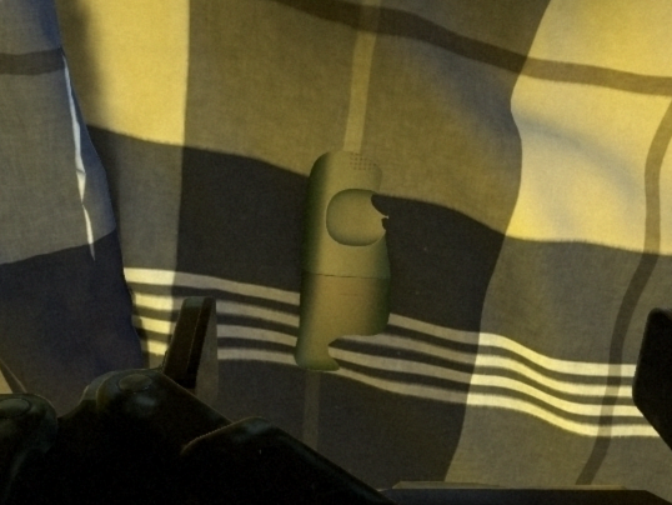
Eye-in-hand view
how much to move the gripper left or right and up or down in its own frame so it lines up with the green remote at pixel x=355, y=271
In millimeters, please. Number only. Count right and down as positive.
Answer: 4, 57
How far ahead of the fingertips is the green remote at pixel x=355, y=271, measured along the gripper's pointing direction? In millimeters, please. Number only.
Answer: 187
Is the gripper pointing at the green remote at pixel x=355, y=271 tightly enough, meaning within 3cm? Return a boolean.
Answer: False
